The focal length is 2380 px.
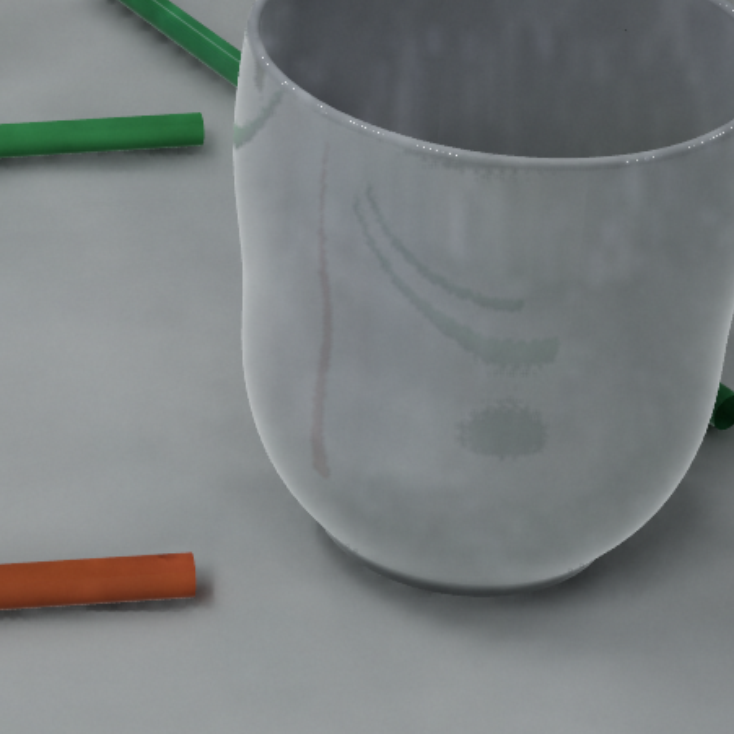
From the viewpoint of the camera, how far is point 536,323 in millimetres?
380

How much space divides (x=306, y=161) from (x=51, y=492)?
103mm

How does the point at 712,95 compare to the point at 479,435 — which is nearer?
the point at 479,435

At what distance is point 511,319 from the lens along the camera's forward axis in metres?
0.379

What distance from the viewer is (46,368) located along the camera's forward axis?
48.8 cm

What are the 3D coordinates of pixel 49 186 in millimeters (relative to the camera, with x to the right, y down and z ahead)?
(-74, -42, 555)

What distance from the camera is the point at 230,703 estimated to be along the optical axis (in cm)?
40.2

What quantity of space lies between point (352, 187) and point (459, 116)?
86 mm

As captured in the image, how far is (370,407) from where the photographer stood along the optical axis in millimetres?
397

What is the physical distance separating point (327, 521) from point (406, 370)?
4.5 centimetres

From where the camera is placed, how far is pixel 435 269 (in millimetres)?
376

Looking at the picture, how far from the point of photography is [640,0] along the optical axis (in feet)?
1.437

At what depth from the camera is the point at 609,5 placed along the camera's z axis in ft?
1.451

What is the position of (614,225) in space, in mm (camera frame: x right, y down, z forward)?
(39, -22, 374)

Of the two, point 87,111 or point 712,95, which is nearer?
point 712,95

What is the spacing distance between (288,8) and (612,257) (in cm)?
8.4

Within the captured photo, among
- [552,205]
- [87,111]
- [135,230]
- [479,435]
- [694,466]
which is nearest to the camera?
[552,205]
